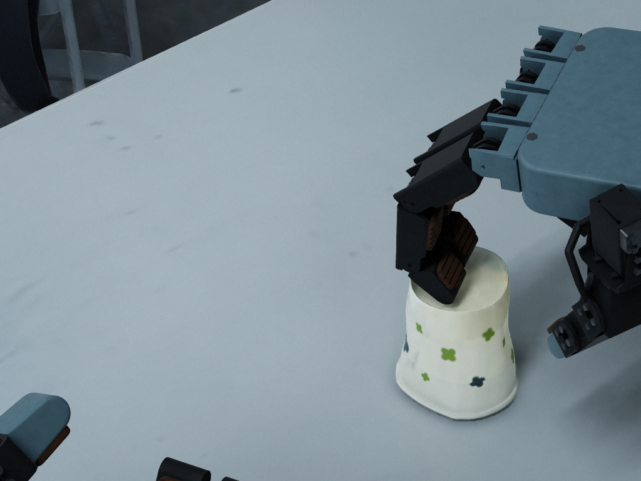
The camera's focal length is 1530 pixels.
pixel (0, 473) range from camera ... 53 cm
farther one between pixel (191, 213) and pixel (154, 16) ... pixel (154, 16)
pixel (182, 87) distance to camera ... 110 cm
